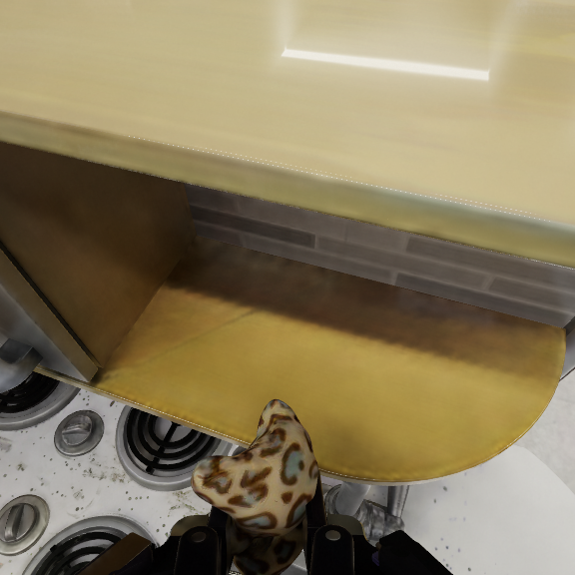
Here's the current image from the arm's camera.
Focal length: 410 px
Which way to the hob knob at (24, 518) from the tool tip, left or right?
left
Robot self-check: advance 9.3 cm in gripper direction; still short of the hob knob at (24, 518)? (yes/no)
yes
